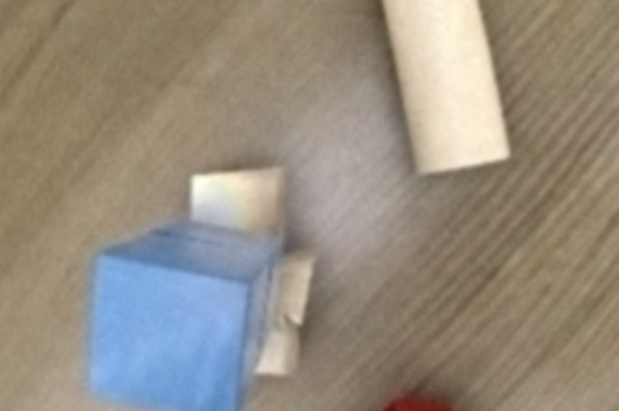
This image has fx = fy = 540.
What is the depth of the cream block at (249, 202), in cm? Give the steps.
Actual span ≈ 2.7 cm
Edges: (190, 202), (283, 202)
Span in pixels = 283 - 190 = 93 px
Distance = focal length * actual span / span in pixels = 540 * 2.7 / 93 = 15.7 cm
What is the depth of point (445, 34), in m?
0.153
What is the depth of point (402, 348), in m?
0.188
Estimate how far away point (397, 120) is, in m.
0.184
